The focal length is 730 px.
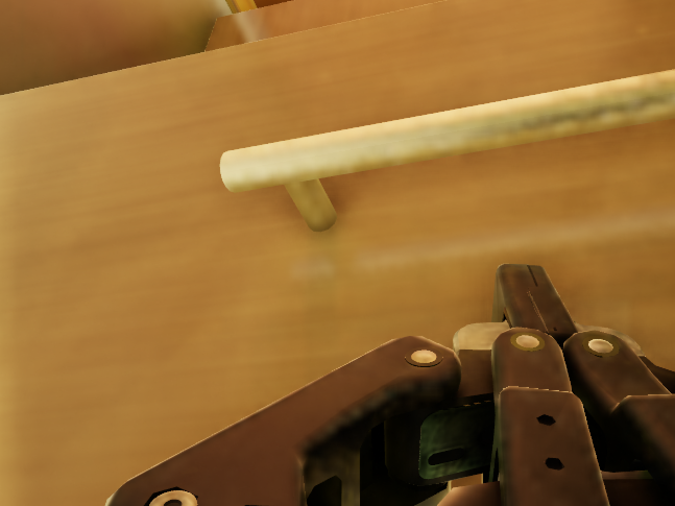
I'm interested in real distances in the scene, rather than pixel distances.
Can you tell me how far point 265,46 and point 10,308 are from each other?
0.135 meters

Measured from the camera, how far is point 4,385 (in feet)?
0.750

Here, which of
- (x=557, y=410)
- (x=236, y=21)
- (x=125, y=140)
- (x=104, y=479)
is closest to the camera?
(x=557, y=410)

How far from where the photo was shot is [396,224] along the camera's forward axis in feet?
0.702

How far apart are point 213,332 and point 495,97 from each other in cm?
11.5

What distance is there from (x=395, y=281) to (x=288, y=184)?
4.1 cm

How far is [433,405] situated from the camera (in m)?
0.113

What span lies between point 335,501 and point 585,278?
101mm

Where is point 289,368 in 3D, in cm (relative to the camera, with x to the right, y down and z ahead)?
(-1.2, 3.0, 19.6)

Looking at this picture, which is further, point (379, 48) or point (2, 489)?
point (379, 48)

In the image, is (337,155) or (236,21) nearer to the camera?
(337,155)

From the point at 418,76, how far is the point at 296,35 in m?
0.067

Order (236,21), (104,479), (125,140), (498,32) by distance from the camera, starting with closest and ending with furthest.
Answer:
(104,479) < (498,32) < (125,140) < (236,21)

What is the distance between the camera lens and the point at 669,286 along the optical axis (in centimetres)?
17.1

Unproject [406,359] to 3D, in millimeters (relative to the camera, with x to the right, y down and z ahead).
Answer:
(11, 17, 117)

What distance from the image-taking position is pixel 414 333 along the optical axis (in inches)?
7.43

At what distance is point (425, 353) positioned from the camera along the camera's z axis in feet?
0.388

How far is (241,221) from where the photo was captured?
9.36 inches

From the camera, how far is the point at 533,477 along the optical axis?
0.083 m

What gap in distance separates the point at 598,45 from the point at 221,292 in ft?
0.474

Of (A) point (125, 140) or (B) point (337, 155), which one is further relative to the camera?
(A) point (125, 140)

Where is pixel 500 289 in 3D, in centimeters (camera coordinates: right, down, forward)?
(3.5, 0.8, 15.6)

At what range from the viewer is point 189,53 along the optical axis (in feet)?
2.954
